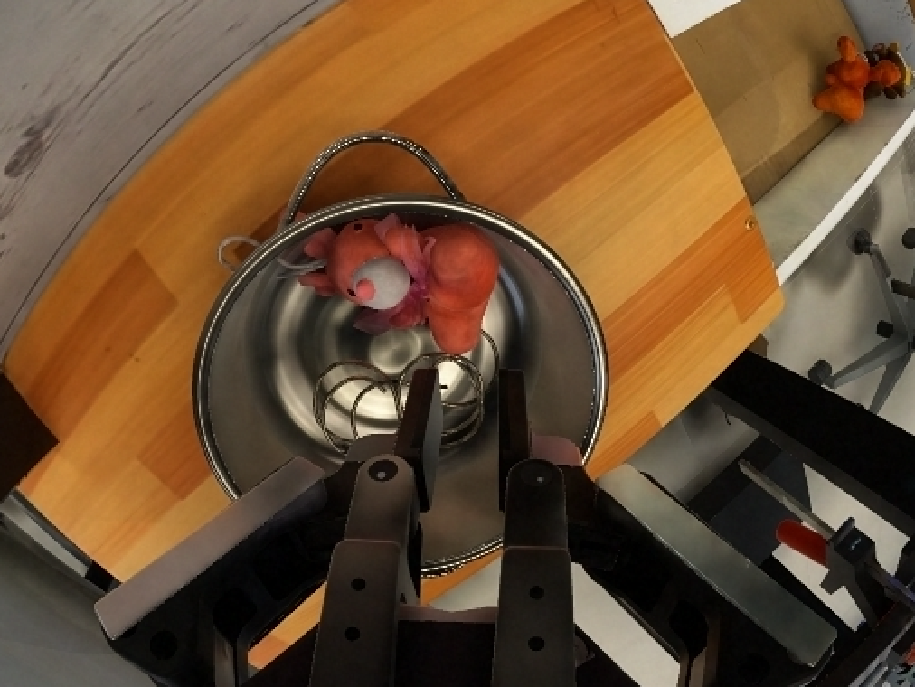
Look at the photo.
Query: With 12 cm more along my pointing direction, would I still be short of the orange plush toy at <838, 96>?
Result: Yes
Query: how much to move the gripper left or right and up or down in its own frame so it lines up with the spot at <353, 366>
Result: Left by 4.8 cm, down by 1.2 cm
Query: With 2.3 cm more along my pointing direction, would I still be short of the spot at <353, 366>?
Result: Yes
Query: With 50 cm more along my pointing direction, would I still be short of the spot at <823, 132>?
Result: No
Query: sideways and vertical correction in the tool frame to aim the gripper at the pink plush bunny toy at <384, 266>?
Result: Left by 2.6 cm, up by 3.6 cm
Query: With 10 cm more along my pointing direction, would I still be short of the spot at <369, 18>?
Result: No
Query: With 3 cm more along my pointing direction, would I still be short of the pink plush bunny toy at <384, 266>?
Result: No
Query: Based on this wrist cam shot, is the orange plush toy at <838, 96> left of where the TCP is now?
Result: No
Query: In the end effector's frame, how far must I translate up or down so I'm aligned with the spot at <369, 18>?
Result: Up by 11.7 cm
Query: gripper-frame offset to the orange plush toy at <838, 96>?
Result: Right by 28.8 cm, up by 11.5 cm, forward by 22.2 cm
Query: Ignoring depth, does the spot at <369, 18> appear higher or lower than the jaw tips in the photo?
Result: Higher
